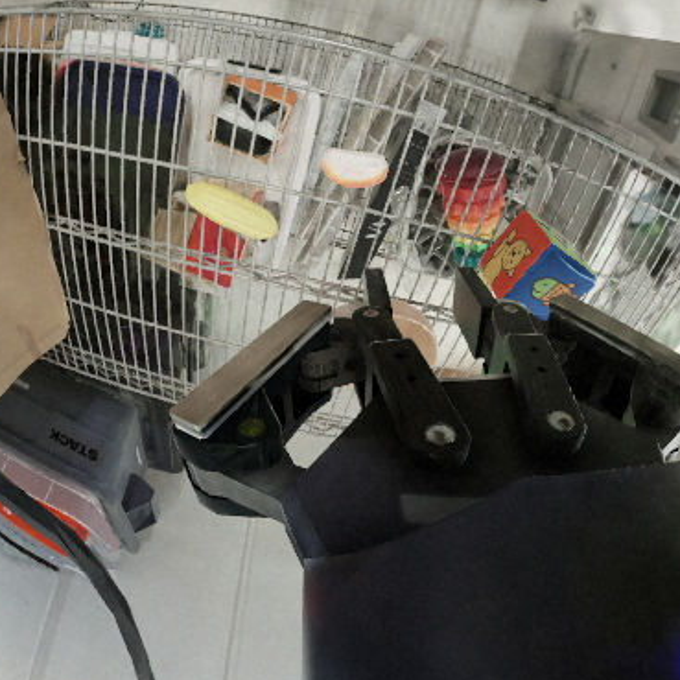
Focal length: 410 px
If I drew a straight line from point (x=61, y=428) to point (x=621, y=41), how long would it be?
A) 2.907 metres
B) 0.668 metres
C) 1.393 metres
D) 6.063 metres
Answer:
C
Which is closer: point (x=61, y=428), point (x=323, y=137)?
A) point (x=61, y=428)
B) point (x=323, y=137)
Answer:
A
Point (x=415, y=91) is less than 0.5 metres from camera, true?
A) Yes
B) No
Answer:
B
